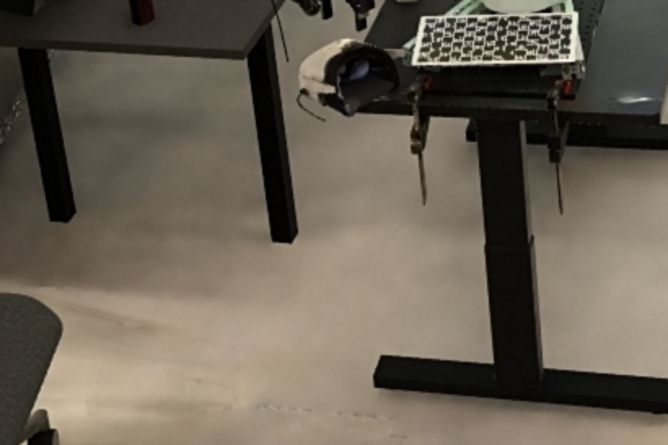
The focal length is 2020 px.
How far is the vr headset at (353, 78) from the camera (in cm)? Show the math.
Real size ~ 19.8 cm
Edge pixels: (299, 68), (399, 87)
Size in the image = sqrt((399 - 299)**2 + (87 - 68)**2) = 102 px
Distance from the camera = focal length * real size / size in the image = 2020 * 19.8 / 102 = 392.1 cm
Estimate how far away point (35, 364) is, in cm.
373.1
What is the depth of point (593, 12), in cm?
395.9
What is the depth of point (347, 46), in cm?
379.9
